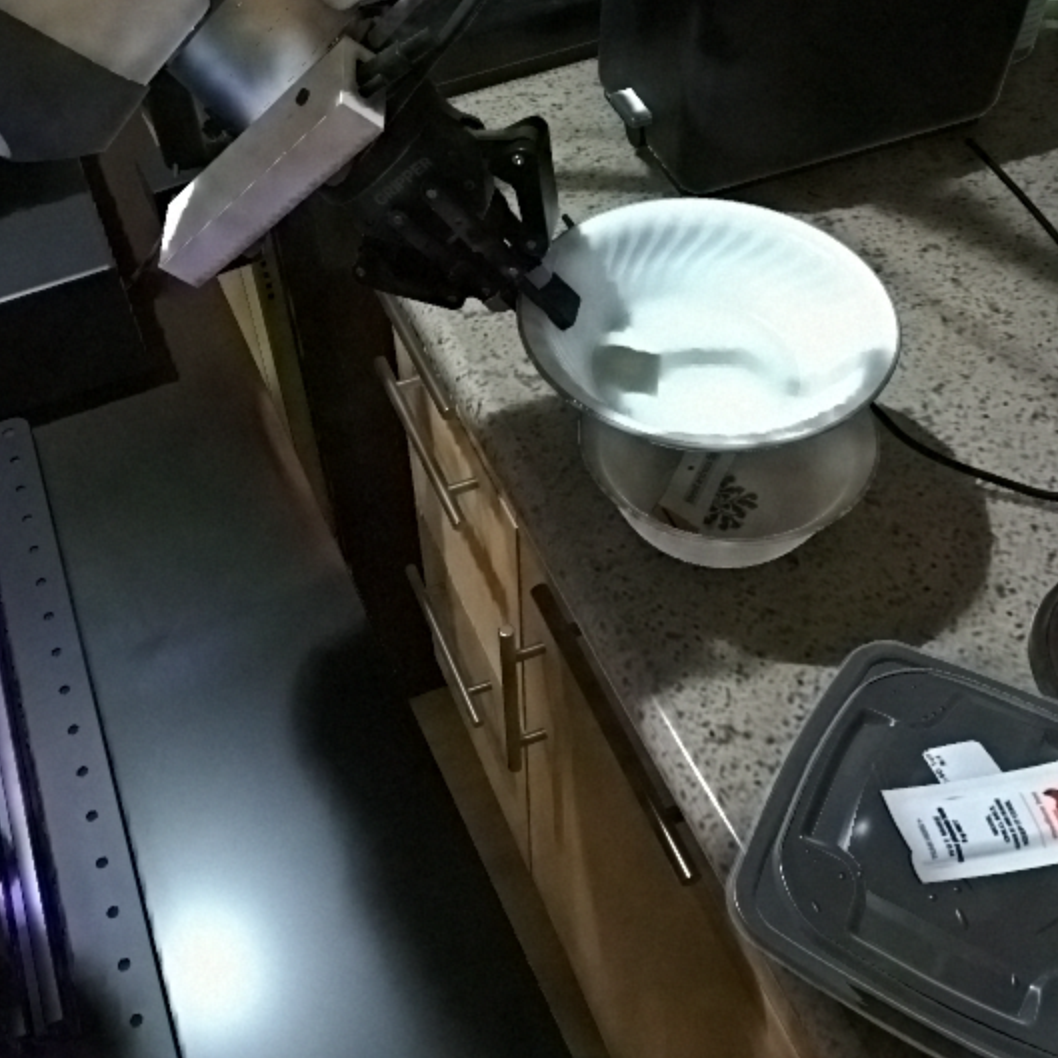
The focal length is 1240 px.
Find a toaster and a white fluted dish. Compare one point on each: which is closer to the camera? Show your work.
Toaster: at (729, 15), depth ≈ 74.9 cm
White fluted dish: at (723, 343), depth ≈ 64.7 cm
Comparison: 64.7 < 74.9
Closer: white fluted dish
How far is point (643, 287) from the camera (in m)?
0.67
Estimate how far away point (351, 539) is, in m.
1.33
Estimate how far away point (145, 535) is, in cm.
72.5
